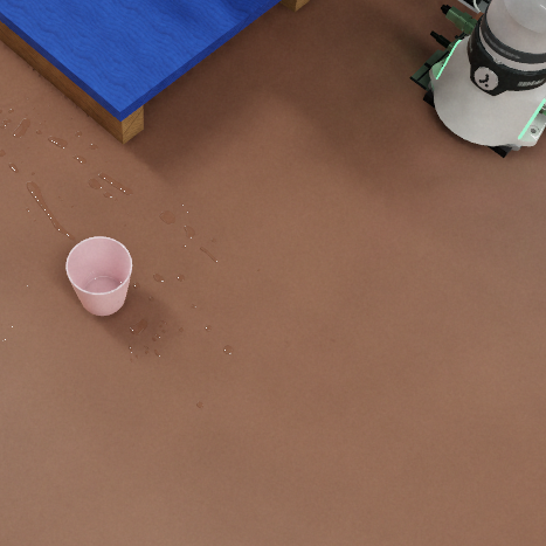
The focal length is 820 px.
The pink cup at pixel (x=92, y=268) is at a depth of 101 centimeters.
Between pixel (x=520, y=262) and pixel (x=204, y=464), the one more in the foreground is pixel (x=204, y=464).
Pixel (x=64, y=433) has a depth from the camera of 93 centimeters.
